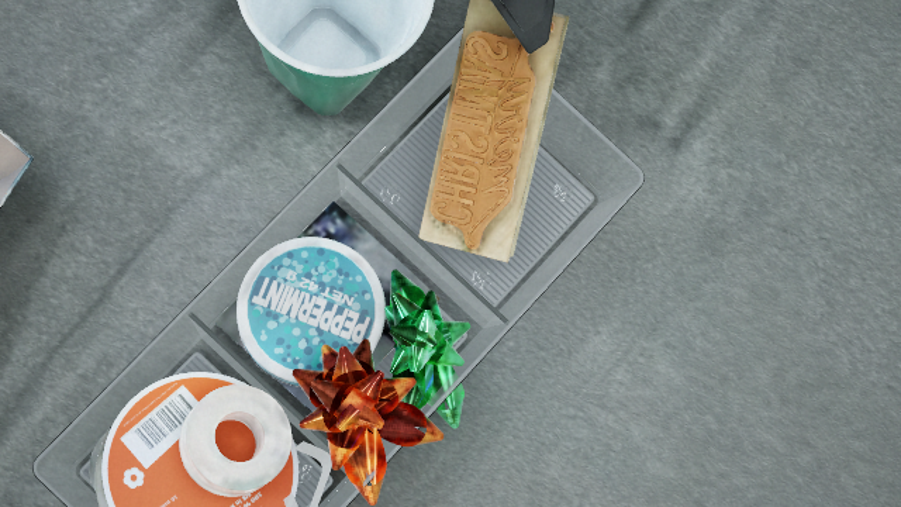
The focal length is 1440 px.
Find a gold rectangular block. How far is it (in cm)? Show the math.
Location: (486, 159)
Edges: (444, 117), (540, 139)
Size in the image = sqrt((540 - 444)**2 + (139 - 117)**2) = 98 px
Actual size ~ 5.3 cm
Distance = focal length * actual size / size in the image = 1440 * 5.3 / 98 = 77.9 cm
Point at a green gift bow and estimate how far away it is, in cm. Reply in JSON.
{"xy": [430, 361], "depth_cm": 76.5}
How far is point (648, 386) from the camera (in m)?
0.814
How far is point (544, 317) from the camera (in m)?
0.814
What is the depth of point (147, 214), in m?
0.797
